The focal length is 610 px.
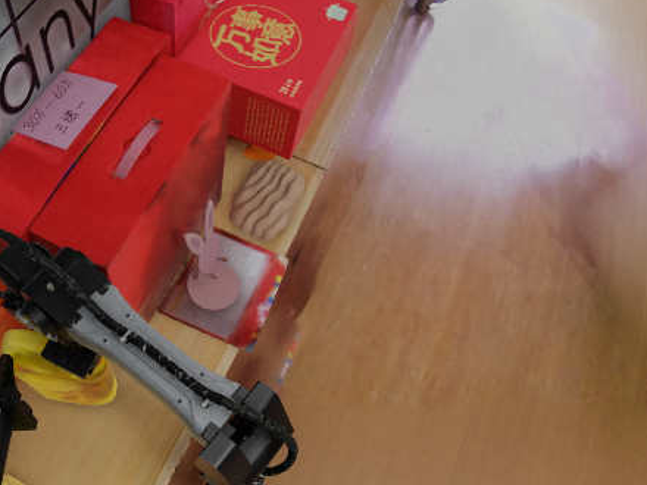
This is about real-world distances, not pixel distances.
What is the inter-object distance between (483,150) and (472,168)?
4.16 inches

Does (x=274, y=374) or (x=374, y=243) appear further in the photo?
(x=374, y=243)

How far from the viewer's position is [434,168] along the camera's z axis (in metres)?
2.21

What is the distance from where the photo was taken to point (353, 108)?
4.439ft

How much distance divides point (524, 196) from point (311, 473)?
4.172 feet

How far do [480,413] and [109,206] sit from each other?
4.731 feet

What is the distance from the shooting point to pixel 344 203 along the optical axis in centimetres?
207.0

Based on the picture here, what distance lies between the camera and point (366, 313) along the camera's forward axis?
190.2 cm

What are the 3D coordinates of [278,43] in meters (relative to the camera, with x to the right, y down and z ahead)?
(-0.075, -0.363, 1.077)

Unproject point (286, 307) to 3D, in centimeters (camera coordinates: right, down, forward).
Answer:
(-11.2, 19.9, 185.9)

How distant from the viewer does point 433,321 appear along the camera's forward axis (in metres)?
1.93

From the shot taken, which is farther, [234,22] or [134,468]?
[234,22]

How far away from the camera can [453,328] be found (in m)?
1.94

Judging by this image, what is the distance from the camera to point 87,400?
0.92 m

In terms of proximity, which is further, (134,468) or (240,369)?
(240,369)

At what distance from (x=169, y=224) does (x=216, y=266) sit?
22.5 cm

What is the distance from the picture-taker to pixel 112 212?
0.74m
